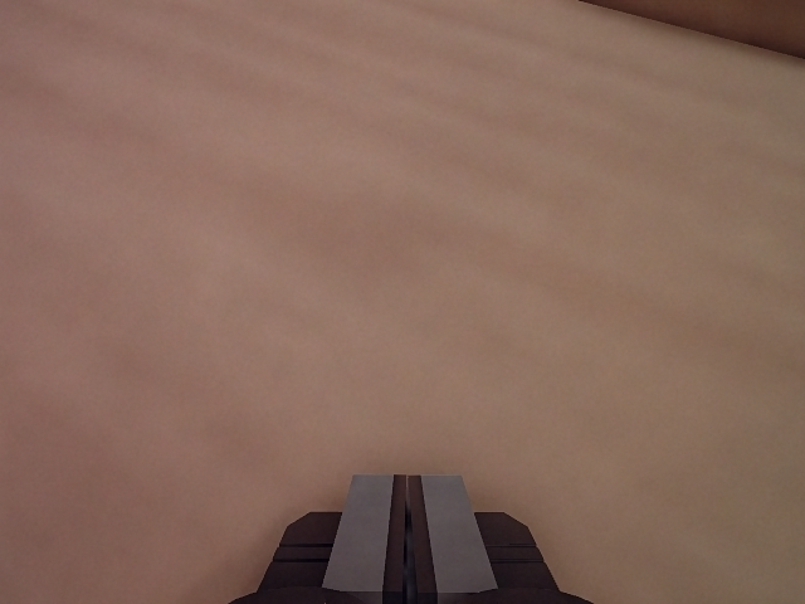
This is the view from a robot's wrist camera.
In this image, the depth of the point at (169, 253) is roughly 6.0 inches.
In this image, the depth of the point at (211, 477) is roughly 4.7 inches.
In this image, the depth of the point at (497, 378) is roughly 4.9 inches.
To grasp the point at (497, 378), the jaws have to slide right.
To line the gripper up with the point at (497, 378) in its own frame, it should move 0.6 inches to the right and 0.7 inches up.
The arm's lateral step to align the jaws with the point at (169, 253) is 1.8 inches to the left.
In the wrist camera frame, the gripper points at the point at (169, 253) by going up.
